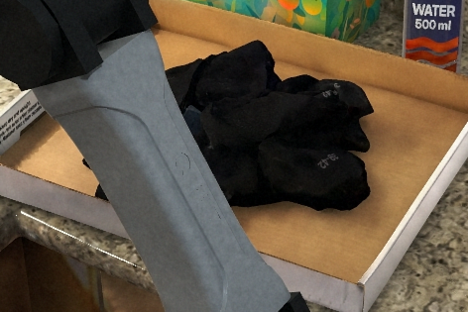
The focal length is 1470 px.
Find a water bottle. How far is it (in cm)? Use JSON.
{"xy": [444, 23], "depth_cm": 145.1}
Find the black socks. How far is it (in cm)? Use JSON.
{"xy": [299, 110], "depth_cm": 137.0}
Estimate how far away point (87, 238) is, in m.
1.312
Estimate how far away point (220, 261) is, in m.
0.880
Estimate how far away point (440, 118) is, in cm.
145.3
